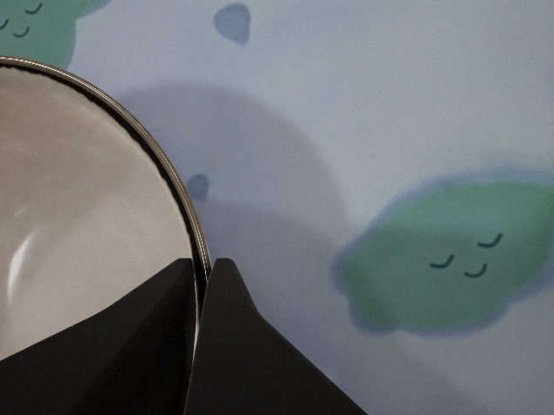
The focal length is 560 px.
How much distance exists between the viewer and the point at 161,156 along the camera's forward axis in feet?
0.348

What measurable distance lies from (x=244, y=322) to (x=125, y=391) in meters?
0.016

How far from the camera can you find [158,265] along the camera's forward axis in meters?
0.155

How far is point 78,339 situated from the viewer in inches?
2.53

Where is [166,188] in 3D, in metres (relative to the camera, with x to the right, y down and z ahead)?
(-0.021, -0.004, 0.108)

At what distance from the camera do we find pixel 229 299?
0.080 meters

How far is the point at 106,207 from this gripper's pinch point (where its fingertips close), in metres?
0.061

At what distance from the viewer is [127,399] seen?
0.209 feet

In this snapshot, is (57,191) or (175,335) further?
(57,191)

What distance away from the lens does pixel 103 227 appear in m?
0.159

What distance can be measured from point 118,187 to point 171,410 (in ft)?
0.259

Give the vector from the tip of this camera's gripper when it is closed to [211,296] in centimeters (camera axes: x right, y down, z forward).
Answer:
(0.5, -0.2, -3.0)

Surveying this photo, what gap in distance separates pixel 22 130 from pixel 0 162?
1.5 centimetres

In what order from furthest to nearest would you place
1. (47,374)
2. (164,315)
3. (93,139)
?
(93,139) → (164,315) → (47,374)

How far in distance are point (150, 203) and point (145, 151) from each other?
4.6cm

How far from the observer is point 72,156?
152 mm

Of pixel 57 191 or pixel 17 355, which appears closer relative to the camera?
pixel 17 355

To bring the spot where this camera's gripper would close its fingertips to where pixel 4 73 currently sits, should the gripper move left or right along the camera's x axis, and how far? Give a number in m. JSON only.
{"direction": "left", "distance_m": 0.043}

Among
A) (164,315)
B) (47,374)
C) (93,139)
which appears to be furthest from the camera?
(93,139)

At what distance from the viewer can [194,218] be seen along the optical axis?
0.342 ft

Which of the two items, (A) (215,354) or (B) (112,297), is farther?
(B) (112,297)

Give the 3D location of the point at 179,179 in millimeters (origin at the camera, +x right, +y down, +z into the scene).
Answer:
(-18, -5, 106)

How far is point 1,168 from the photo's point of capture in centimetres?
15.4

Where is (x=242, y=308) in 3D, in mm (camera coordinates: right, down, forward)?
(-5, 14, 76)

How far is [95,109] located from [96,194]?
5.0 centimetres

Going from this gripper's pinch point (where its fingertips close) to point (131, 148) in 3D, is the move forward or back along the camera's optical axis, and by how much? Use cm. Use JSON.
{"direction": "forward", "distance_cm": 2.5}
